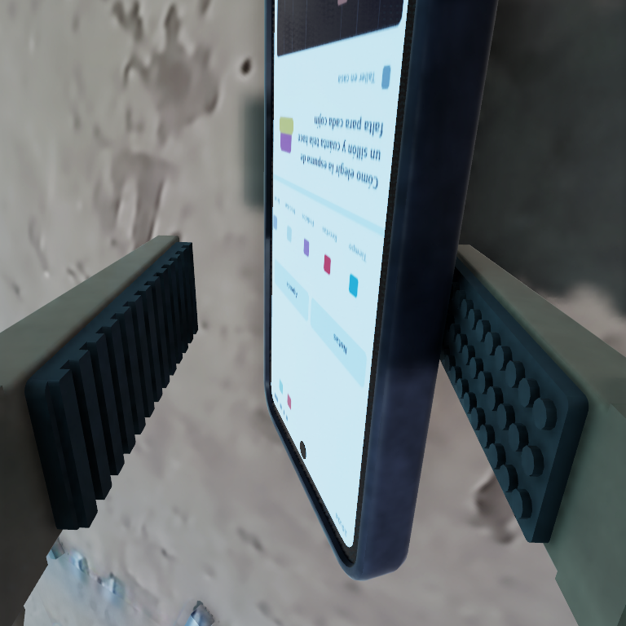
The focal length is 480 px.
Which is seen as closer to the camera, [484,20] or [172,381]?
[484,20]

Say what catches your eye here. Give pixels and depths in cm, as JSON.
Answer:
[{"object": "smartphone", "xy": [337, 102], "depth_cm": 9.1}]

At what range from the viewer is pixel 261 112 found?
5.81 inches

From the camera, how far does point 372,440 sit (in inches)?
3.47

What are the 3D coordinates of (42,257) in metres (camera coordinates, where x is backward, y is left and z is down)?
(-0.262, 0.146, -0.030)

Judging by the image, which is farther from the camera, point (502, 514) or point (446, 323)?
point (502, 514)

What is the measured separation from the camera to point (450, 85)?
0.07 metres

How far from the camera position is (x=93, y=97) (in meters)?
0.19

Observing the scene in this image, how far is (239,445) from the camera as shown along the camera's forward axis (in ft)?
0.68

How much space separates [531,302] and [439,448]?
89 millimetres

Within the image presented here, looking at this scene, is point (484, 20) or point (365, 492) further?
point (365, 492)

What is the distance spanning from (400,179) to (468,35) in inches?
0.78

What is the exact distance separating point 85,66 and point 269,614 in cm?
25.5

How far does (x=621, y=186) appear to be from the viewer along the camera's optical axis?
99 mm

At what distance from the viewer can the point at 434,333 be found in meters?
0.08

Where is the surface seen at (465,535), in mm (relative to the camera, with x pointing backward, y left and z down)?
(-150, -47, 69)

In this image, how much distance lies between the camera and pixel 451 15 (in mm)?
62

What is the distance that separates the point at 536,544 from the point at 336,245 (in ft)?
0.34
